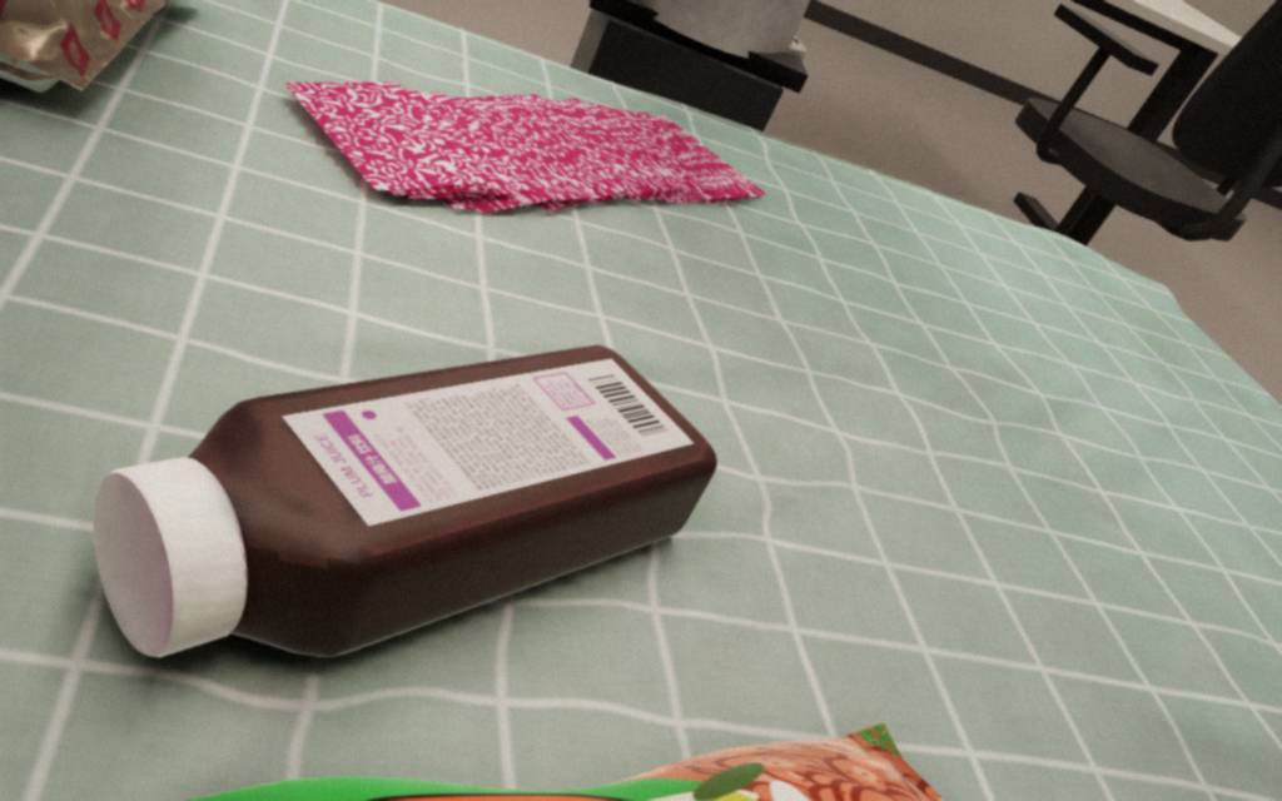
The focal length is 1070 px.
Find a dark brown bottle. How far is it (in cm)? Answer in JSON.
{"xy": [379, 474], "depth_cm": 25.1}
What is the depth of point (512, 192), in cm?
46.8
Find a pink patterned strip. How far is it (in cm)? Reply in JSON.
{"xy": [654, 154], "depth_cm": 57.3}
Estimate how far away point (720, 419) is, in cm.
40.3
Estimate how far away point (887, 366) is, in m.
0.496
